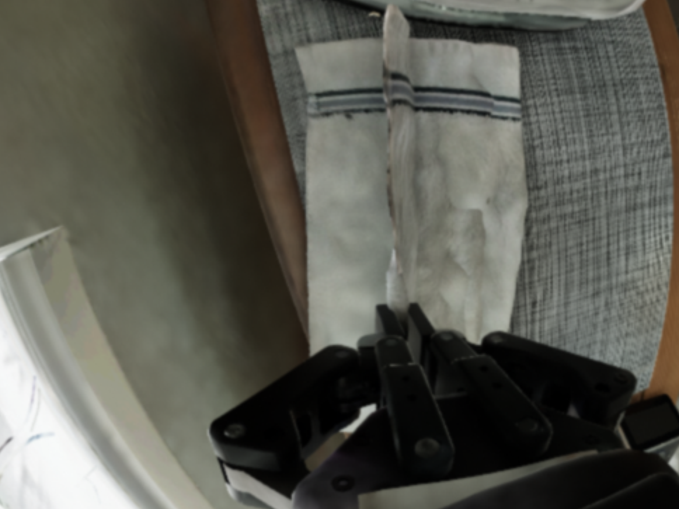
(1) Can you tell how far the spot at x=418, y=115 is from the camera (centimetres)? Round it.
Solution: About 21 centimetres.
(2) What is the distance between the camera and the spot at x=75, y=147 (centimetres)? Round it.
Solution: About 16 centimetres.
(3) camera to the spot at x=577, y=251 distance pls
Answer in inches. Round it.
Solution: About 10 inches.
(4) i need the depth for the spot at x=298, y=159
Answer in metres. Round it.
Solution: About 0.23 metres.
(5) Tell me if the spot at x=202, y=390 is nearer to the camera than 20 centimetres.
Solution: Nope.
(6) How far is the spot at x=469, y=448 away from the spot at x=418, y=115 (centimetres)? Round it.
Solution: About 20 centimetres.
